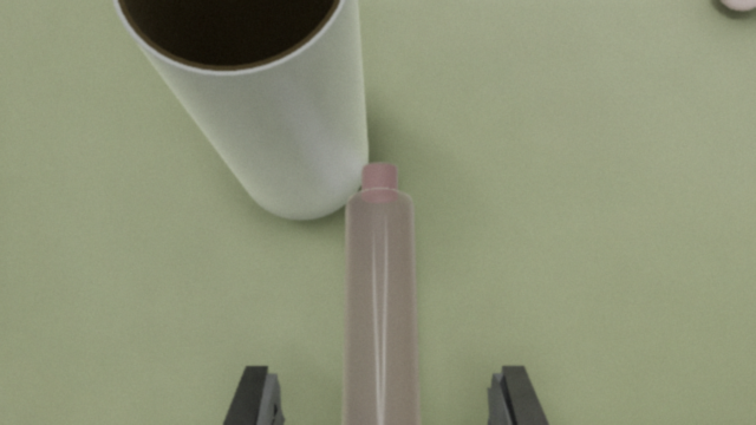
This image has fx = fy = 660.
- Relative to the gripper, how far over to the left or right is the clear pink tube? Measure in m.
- Close to 0.002 m to the left.
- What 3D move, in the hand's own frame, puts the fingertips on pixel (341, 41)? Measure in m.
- Move 0.008 m to the left, 0.069 m up and 0.013 m forward.
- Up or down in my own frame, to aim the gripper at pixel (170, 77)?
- To aim directly at pixel (170, 77), the end effector must shift, in its own frame, up.
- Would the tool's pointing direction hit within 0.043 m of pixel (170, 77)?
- no
